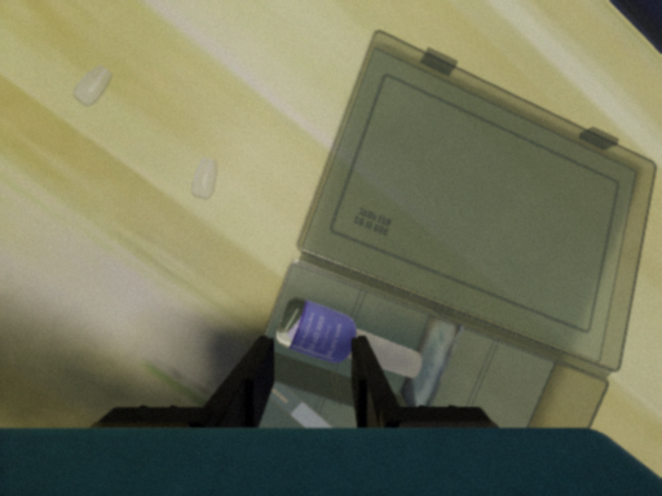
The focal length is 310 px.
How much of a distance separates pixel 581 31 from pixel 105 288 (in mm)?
334

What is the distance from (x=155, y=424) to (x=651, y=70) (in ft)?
1.064

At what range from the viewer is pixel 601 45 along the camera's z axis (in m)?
0.201

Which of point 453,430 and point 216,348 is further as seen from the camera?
point 216,348

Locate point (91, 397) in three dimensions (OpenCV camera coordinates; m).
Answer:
(-0.146, 0.091, 0.191)

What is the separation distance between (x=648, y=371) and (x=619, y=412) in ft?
0.118

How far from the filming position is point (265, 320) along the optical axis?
196mm

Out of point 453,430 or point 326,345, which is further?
point 326,345

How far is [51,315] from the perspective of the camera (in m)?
0.185

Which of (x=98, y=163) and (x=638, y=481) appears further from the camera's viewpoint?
(x=98, y=163)

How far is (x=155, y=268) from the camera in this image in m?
0.188

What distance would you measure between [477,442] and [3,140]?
25.9 centimetres

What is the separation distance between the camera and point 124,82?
0.178 meters

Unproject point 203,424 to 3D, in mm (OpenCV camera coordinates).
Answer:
(-31, 43, 76)

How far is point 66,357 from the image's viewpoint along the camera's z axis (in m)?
0.188

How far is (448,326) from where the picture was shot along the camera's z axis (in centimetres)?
18.1

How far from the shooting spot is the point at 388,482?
0.174 feet
